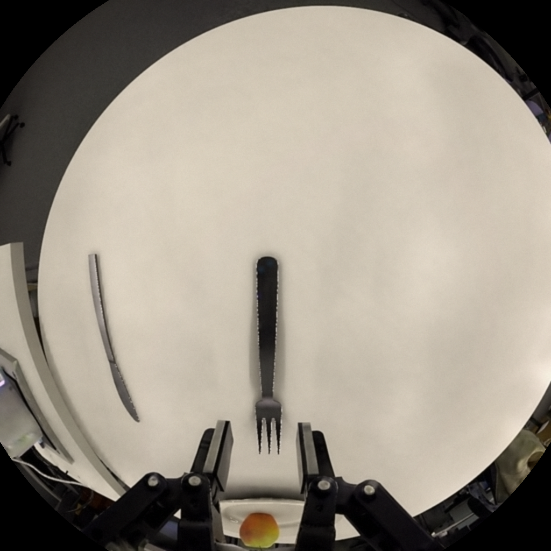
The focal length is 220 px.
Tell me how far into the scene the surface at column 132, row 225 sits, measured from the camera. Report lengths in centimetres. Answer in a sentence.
The camera is separated from the surface at column 132, row 225 by 15.7 centimeters.
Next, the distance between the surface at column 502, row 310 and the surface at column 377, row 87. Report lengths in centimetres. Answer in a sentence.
In the real scene, the surface at column 502, row 310 and the surface at column 377, row 87 are separated by 29.4 centimeters, point to point.
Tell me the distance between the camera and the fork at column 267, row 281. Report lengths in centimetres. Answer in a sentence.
The fork at column 267, row 281 has a depth from the camera of 16.2 centimeters.
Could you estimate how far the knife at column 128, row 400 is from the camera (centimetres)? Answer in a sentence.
The range from the camera to the knife at column 128, row 400 is 18.7 centimeters.
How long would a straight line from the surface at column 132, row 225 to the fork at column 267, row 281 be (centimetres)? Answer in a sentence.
The real-world distance between the surface at column 132, row 225 and the fork at column 267, row 281 is approximately 12.5 centimeters.
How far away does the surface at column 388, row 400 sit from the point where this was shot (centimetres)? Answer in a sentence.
In camera coordinates, the surface at column 388, row 400 has a depth of 18.8 centimeters.
